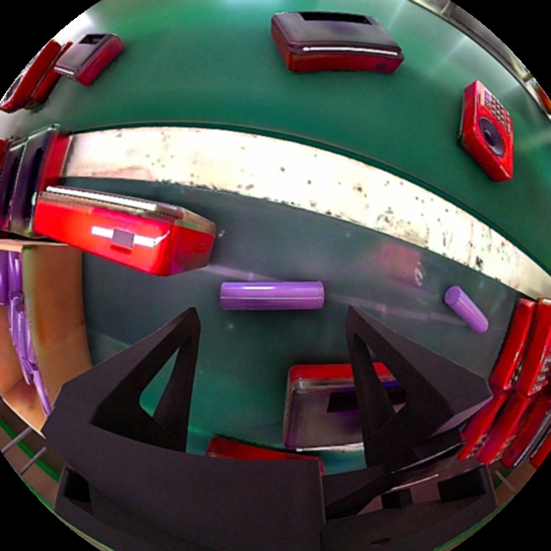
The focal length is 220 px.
The distance between the lens and the radio @ <315, 44> is 108mm.
The estimated depth of pixel <398, 433> from the camera is 54mm.
Measured from the camera, pixel <253, 188> is 145mm away.
The z-distance from the camera to the loose battery @ <301, 300> is 138mm.
Pixel <318, 327> is at a depth of 158mm.
In camera coordinates, pixel <405, 116> has a depth of 144mm.
